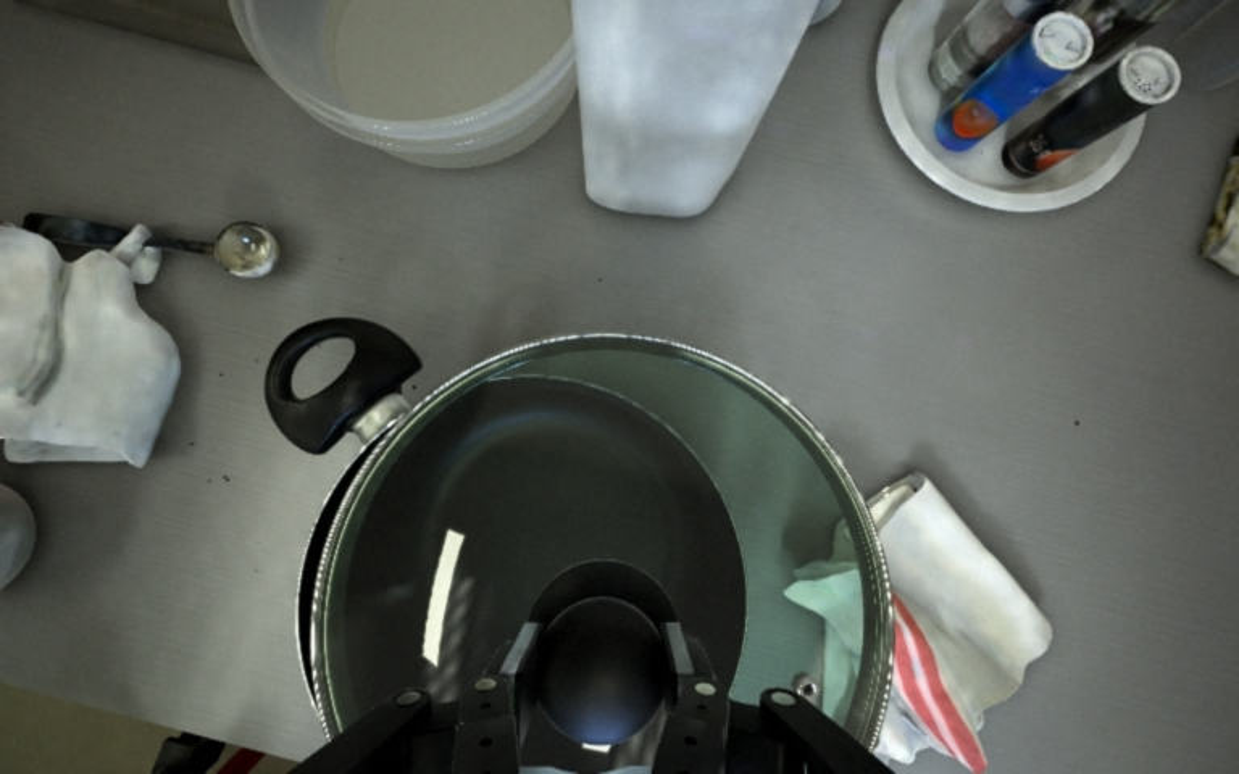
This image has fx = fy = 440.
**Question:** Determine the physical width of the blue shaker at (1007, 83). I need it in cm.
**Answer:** ~3.9cm.

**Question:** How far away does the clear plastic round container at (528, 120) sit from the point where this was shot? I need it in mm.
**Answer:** ~310mm.

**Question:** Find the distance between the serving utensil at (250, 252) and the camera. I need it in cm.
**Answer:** ~35.3cm.

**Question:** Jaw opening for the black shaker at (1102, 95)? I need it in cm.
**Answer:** ~3.9cm.

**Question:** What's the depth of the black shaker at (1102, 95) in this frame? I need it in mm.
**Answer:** ~300mm.

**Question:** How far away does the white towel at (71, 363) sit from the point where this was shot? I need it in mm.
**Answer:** ~320mm.

